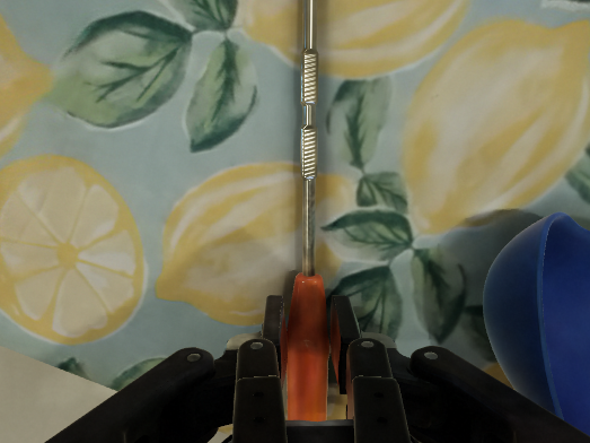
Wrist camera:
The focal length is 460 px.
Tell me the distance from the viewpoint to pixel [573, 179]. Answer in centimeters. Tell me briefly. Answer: Along the camera's viewing axis, pixel [573, 179] is 18.4 centimetres out.
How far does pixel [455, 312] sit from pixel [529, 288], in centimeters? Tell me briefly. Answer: Taking depth into account, pixel [529, 288] and pixel [455, 312] are 6.3 centimetres apart.
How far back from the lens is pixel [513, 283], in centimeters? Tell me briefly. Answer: The range from the camera to pixel [513, 283] is 14.9 centimetres.
